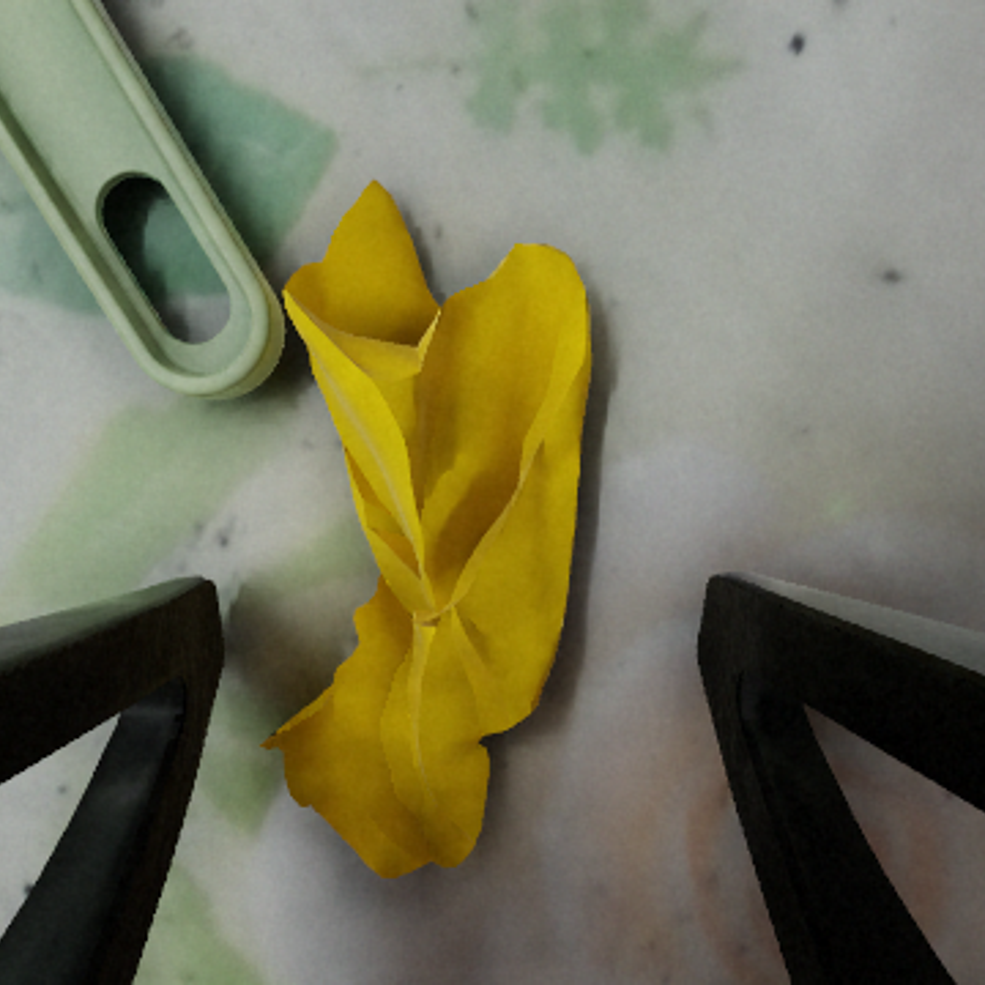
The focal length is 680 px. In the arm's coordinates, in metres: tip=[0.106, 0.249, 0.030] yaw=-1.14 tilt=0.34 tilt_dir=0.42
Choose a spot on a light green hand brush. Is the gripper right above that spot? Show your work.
Light green hand brush: at (69, 53)
Going straight down, the gripper lands at: (457, 612)
Gap right in the picture ≈ -0.047 m
Gap up in the picture ≈ 0.069 m
Picture right, in the arm's axes = (cos(yaw), sin(yaw)) = (cos(-1.14), sin(-1.14)) = (0.418, -0.909)
Picture up, in the arm's axes = (-sin(yaw), cos(yaw)) = (0.909, 0.418)
Move = gap right * picture right + gap up * picture up = -0.047 * (0.418, -0.909) + 0.069 * (0.909, 0.418) = (0.043, 0.072) m
Goal = tip + move = (0.106, 0.249) + (0.043, 0.072) = (0.149, 0.321) m
Distance to move = sqrt(0.043^2 + 0.072^2) = 0.084 m
Lined up (within 0.02 m)? 0.084 >= 0.02, so no
